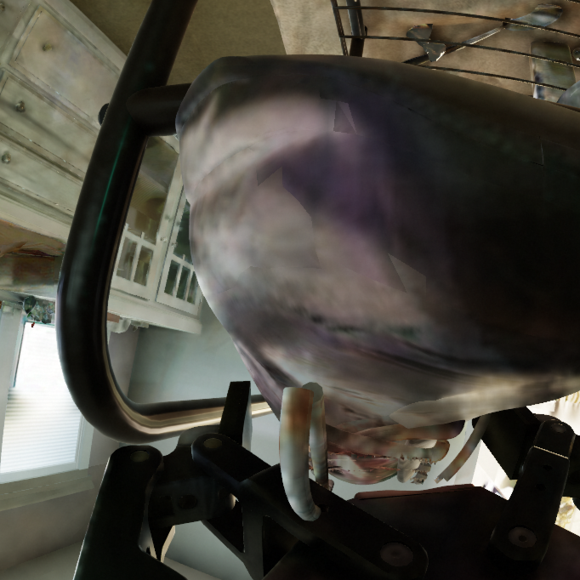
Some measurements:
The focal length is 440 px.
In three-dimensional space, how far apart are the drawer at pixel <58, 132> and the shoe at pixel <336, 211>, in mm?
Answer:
about 1726 millimeters
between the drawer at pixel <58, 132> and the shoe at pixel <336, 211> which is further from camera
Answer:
the drawer
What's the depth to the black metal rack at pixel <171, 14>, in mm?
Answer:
about 114 millimeters
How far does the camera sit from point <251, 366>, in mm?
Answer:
about 111 millimeters
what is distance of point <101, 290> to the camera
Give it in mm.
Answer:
about 105 millimeters
